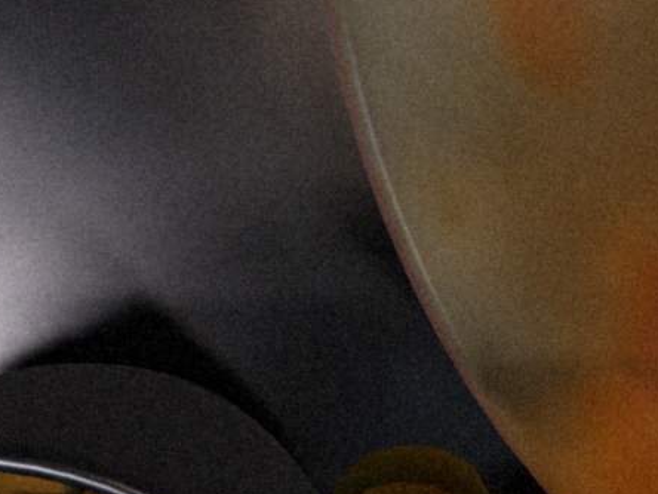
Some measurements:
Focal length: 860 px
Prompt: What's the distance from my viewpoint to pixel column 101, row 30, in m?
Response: From the viewpoint of this photo, pixel column 101, row 30 is 0.228 meters away.

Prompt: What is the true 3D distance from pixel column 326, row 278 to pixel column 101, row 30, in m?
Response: The distance separating pixel column 326, row 278 and pixel column 101, row 30 is roughly 0.088 meters.

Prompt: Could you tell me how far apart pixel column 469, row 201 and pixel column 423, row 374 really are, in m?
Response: Measured point to point, pixel column 469, row 201 and pixel column 423, row 374 are 0.100 meters apart.

